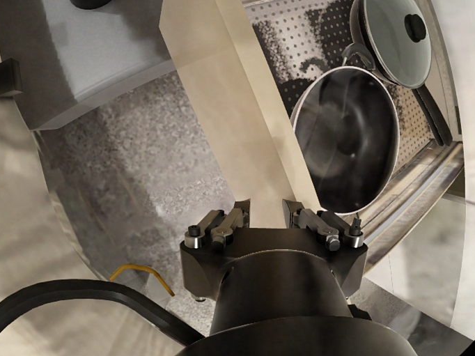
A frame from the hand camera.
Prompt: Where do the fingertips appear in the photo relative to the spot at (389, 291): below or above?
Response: above

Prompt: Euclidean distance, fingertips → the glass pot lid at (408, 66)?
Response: 36.2 cm

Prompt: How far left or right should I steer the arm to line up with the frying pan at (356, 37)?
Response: 16.1 cm to the right

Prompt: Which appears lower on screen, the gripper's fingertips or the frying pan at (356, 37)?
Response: the gripper's fingertips

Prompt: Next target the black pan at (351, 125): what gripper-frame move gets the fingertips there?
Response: 15.9 cm to the right, 6.9 cm up, 21.9 cm forward

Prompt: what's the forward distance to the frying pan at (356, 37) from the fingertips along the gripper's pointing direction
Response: 18.9 cm

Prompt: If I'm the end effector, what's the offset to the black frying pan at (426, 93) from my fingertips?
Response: 33.3 cm to the right, 13.9 cm up, 22.7 cm forward

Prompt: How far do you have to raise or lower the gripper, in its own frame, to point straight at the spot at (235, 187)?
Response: 3.0 cm down

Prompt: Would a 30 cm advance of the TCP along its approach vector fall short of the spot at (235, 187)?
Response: no

